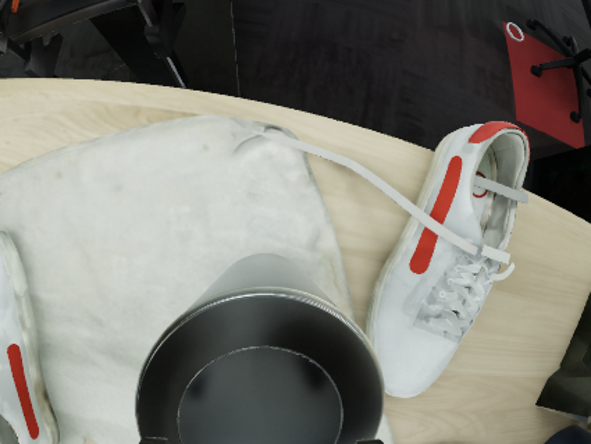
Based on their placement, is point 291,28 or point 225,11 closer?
point 225,11

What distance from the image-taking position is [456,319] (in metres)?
0.22

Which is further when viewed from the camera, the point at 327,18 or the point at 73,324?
the point at 327,18

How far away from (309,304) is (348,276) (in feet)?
0.56

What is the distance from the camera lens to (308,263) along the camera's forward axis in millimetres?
253

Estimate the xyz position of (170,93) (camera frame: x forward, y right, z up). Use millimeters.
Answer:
(251, -106, 113)

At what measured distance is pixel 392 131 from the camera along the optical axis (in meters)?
1.17

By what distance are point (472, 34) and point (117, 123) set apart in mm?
1661

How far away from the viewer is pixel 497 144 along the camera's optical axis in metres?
0.25

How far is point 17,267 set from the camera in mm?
213

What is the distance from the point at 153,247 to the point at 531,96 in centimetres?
180.0

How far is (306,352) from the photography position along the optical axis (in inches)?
3.60

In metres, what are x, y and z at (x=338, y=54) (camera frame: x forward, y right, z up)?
(1.167, 0.181, 0.663)

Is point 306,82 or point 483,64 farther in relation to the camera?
point 483,64

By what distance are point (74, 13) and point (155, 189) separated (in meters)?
0.28

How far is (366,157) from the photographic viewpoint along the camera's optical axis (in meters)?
0.26

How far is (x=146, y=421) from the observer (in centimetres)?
8.5
